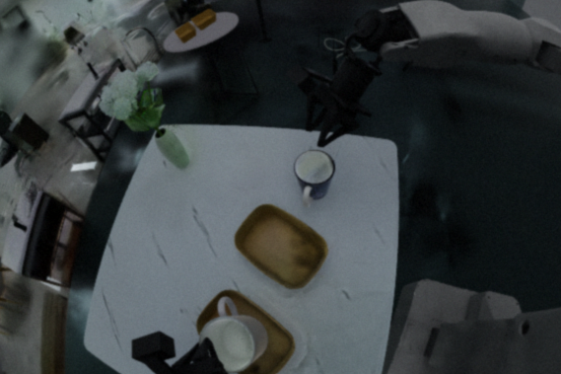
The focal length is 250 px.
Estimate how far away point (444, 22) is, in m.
0.253
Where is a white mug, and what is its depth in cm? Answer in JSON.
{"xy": [242, 348], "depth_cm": 35.7}
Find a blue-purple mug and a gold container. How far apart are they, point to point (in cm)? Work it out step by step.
Blue-purple mug: at (317, 165), depth ~ 50.9 cm
Gold container: at (275, 250), depth ~ 48.5 cm
Offset across the image ~ 19.3 cm
Depth offset = 50.9 - 48.5 = 2.4 cm
Total distance = sqrt(offset across the image**2 + depth offset**2) = sqrt(19.3**2 + 2.4**2) = 19.4 cm
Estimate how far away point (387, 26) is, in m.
0.271
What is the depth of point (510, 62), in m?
0.276
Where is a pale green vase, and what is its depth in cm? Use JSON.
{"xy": [174, 146], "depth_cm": 52.8}
